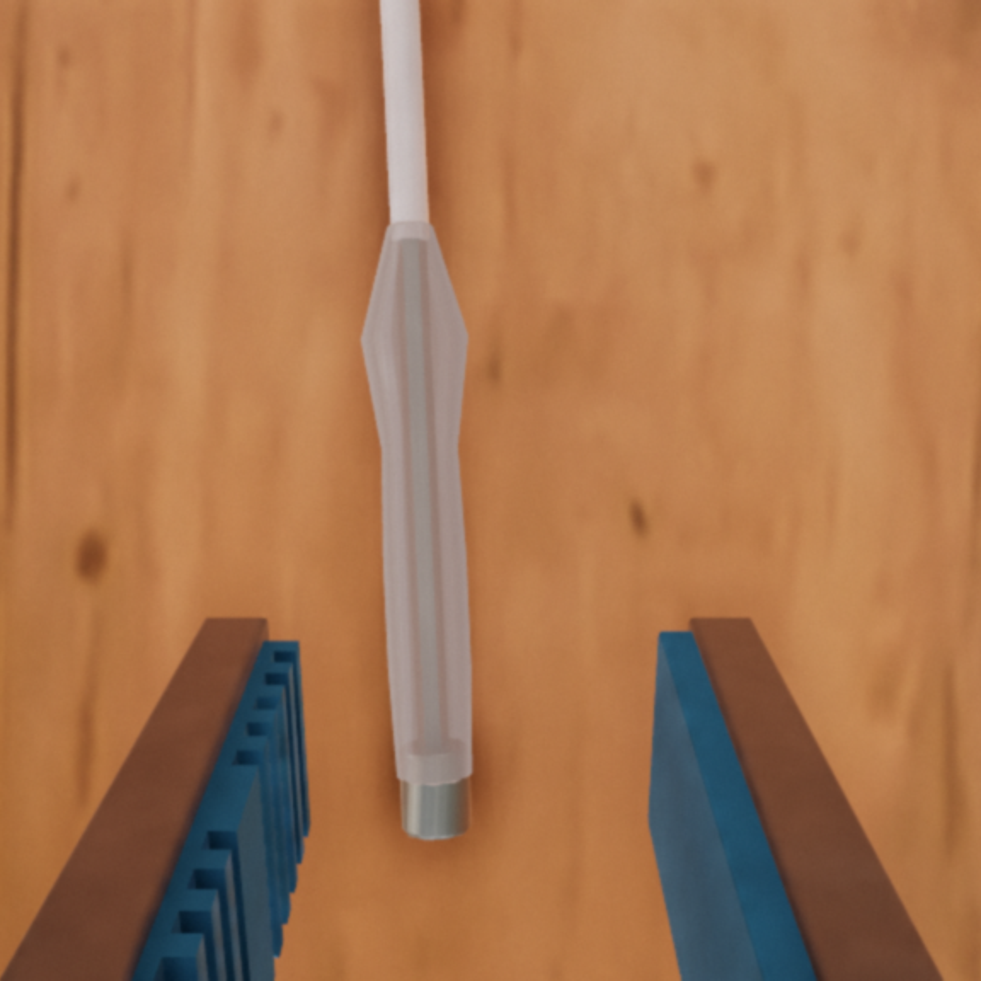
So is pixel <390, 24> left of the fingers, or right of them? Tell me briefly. Left, as far as I can tell.
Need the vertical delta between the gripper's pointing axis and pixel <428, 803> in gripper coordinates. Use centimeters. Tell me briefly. Looks like 2.7 cm down.
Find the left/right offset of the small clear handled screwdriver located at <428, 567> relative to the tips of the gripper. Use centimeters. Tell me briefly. Roughly 0.6 cm left.
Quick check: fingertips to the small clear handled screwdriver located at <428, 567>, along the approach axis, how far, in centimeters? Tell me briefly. 3.4 cm ahead.
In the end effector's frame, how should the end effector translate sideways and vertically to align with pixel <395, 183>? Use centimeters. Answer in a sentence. You'd move 1.0 cm left and 4.6 cm up.
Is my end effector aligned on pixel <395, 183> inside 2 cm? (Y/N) N
